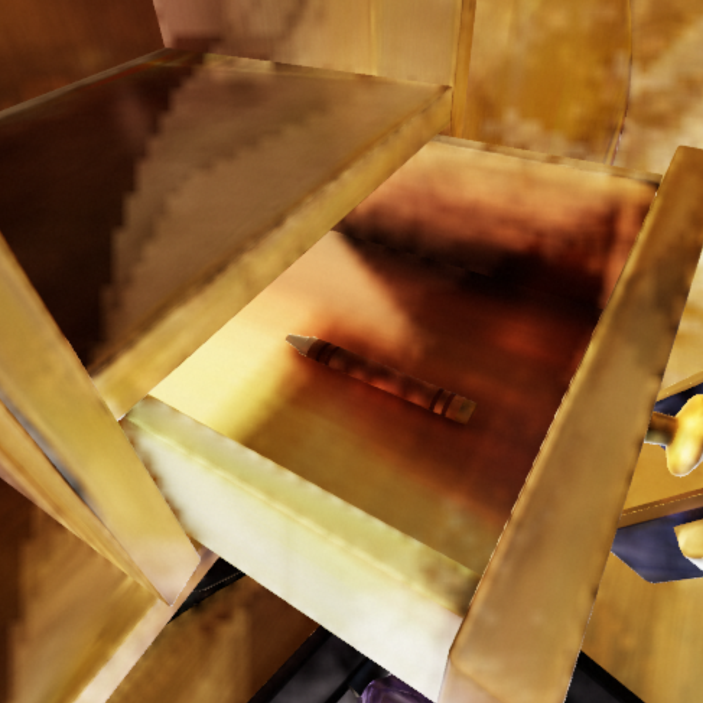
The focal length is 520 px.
* **the surface at [508, 249] → the orange stick located at [442, 397] length (cm):** 9.1
* **estimated depth of the orange stick located at [442, 397] (cm):** 20.5
* **less depth (the surface at [676, 466] vs the surface at [416, 608]):** surface at [416, 608]
* **distance camera to the surface at [236, 553] (cm):** 15.8
